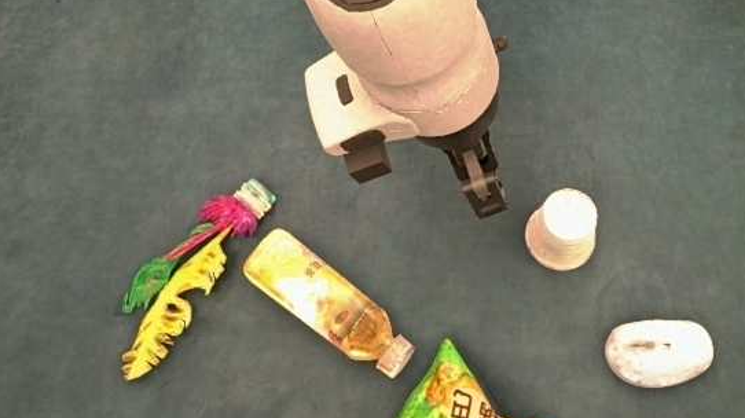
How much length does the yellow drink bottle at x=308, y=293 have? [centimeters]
It comes to about 16.6 centimeters.

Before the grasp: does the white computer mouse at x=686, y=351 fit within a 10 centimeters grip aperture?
yes

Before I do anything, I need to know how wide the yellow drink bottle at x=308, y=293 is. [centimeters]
Somewhere near 5.8 centimeters.

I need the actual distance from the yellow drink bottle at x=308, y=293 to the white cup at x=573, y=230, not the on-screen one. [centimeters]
I'd say 27.1 centimeters.

